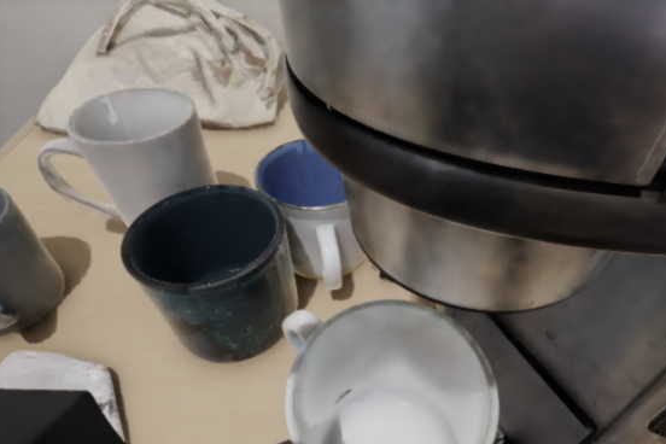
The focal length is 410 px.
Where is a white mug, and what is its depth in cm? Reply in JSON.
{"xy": [413, 425], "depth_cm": 21.6}
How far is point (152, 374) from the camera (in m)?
0.299
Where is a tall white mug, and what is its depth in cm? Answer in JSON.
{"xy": [168, 157], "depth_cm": 30.9}
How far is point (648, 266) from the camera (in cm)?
13.1
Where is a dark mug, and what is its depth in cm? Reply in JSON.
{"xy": [187, 274], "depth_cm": 33.6}
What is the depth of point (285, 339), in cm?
32.1
